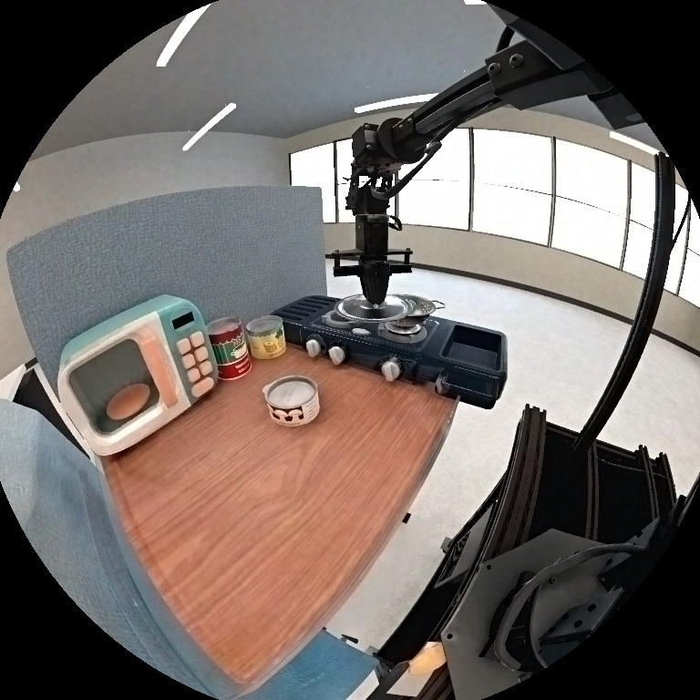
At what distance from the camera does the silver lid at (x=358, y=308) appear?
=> 12.4 inches.
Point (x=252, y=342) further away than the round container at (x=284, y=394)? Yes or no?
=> Yes.
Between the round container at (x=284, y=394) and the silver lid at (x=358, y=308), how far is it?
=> 5.6 inches.
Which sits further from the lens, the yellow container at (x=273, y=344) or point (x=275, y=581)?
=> The yellow container at (x=273, y=344).
